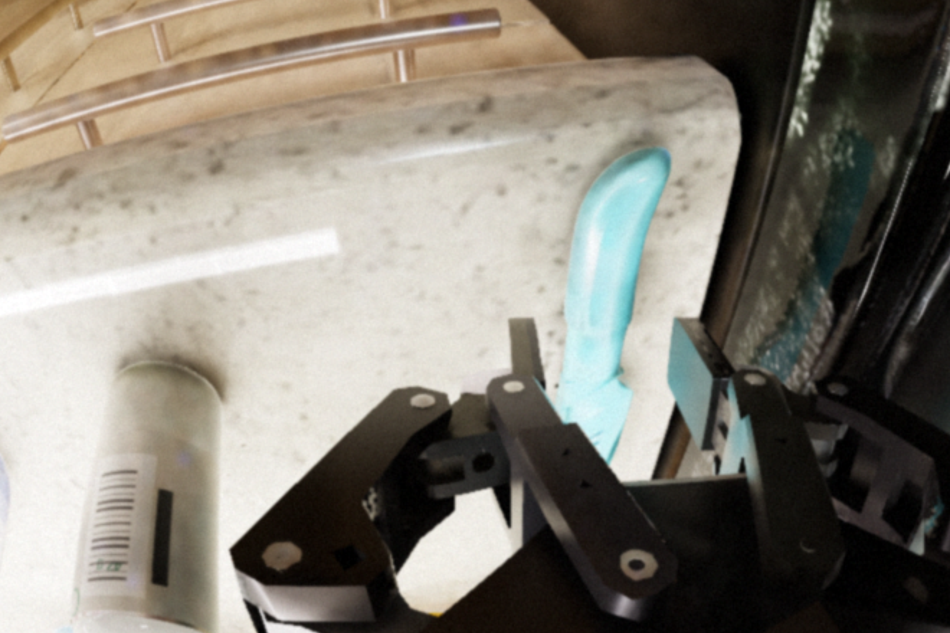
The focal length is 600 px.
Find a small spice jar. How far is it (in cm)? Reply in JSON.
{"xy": [156, 439], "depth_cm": 14.1}
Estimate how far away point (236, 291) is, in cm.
15.8
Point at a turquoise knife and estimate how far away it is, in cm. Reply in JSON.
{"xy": [622, 236], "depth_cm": 16.5}
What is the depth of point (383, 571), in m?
0.07
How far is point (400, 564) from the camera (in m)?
0.10
